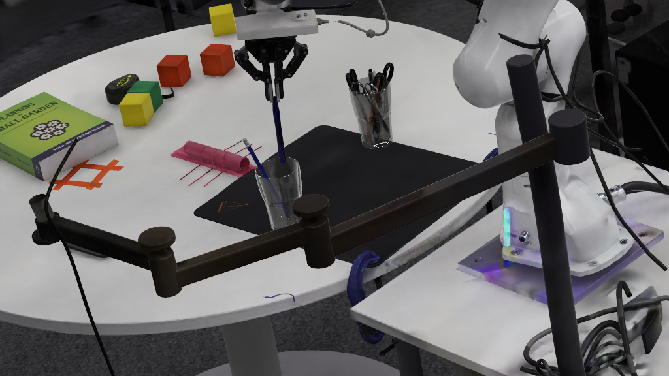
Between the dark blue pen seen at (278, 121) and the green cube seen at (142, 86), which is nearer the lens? The dark blue pen is nearer.
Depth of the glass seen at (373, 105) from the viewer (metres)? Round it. That's 3.7 m.
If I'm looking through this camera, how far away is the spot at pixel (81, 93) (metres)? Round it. It's 4.1 m away.
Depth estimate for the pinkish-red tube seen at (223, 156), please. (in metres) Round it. Around 3.7 m.
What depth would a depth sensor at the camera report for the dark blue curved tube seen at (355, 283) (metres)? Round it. 3.3 m.
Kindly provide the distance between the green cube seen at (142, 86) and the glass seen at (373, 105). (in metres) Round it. Best guess: 0.6 m.
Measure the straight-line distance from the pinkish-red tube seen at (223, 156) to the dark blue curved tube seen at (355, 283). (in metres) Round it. Roughly 0.5 m in a straight line.
